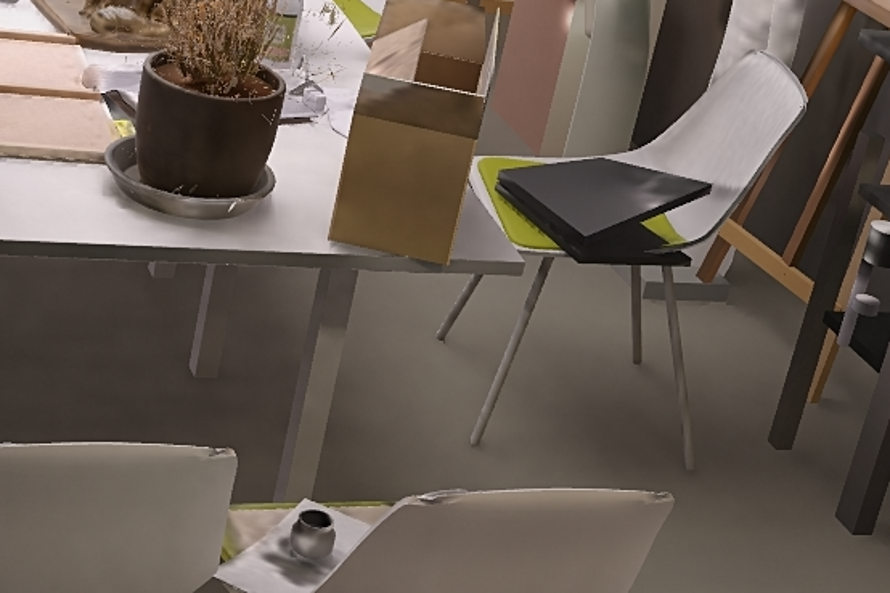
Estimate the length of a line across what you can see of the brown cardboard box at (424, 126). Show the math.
Physical size ≈ 19.2 cm
Opposite edges: (353, 110), (476, 139)
Apparent size = √((476 - 353)² + (139 - 110)²) = 126 px
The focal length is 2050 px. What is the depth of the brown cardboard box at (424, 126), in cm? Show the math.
Distance = focal length · physical size / apparent size = 2050 · 19.2 / 126 = 312.4 cm
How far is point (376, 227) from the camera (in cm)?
318.1
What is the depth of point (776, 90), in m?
4.237
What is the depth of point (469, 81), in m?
3.474
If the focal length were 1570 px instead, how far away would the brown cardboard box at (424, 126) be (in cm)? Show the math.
Distance = focal length · physical size / apparent size = 1570 · 19.2 / 126 = 239.2 cm
